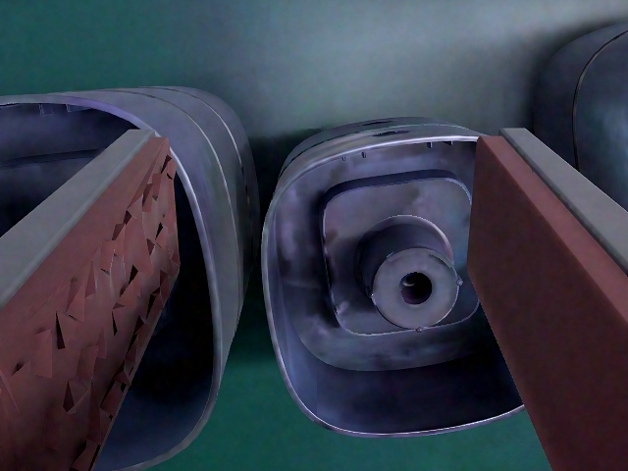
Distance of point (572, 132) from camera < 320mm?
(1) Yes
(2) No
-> 1
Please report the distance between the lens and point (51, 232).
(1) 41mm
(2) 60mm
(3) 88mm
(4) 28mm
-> 2
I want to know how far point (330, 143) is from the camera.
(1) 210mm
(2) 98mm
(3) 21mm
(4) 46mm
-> 1
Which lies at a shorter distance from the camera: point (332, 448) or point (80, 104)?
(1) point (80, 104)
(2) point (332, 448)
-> 1
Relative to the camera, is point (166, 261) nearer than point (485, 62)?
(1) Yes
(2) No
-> 1
